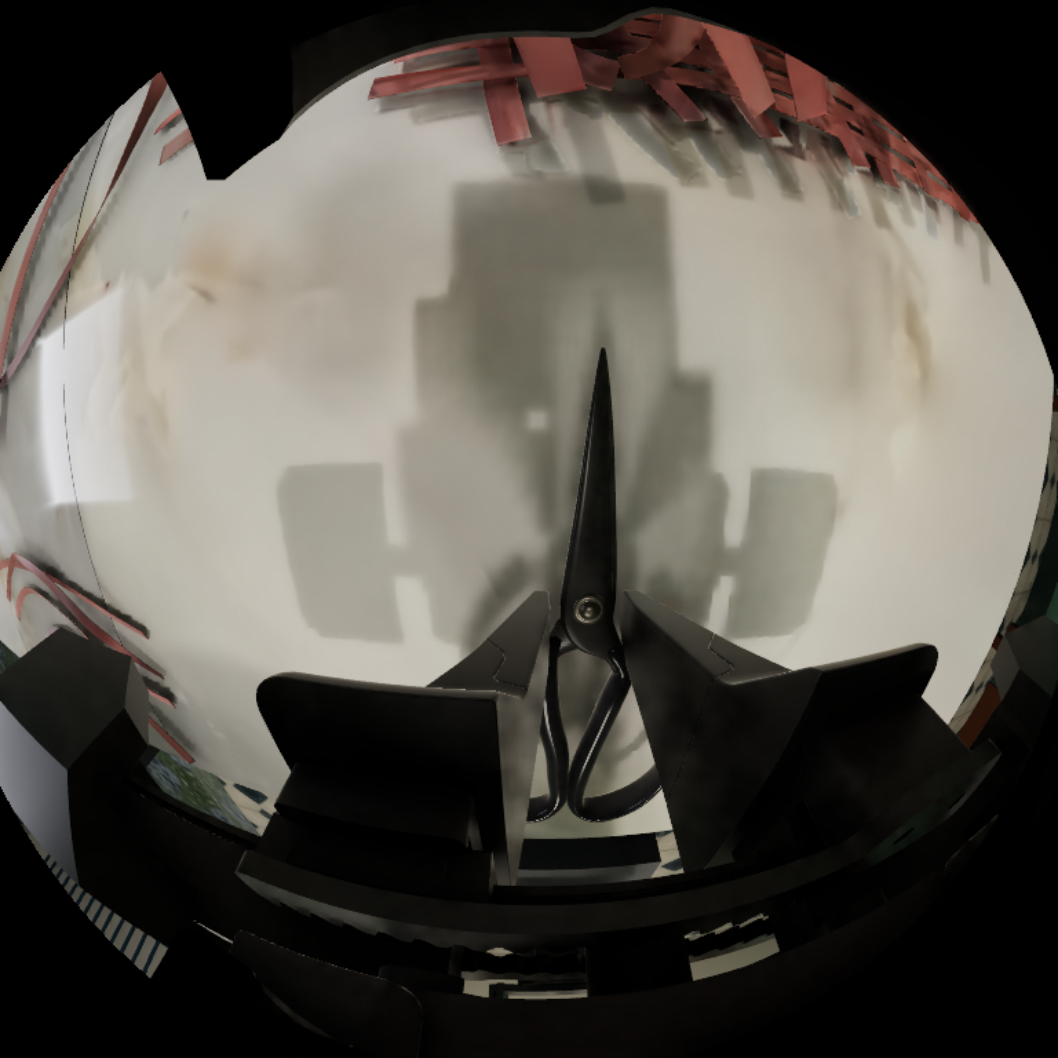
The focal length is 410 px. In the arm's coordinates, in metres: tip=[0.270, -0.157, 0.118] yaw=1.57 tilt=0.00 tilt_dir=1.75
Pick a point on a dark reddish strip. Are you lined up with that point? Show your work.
Dark reddish strip: pixel (86, 619)
Spot straight below the gripper: (572, 578)
Error right in the picture ≈ -0.289 m
Error up in the picture ≈ -0.043 m
Picture right, in the arm's axes = (cos(yaw), sin(yaw)) = (cos(1.57), sin(1.57)) = (0.001, 1.000)
Picture up, in the arm's axes = (-sin(yaw), cos(yaw)) = (-1.000, 0.001)
Move = error right × picture right + error up × picture up = -0.289 × (0.001, 1.000) + (-0.043) × (-1.000, 0.001) = (0.043, -0.289) m
Goal = tip + move = (0.270, -0.157) + (0.043, -0.289) = (0.313, -0.446) m
Distance to move = √(0.043² + (-0.289)²) = 0.292 m
Lined up (within 0.02 m)? 0.292 ≥ 0.02, so no
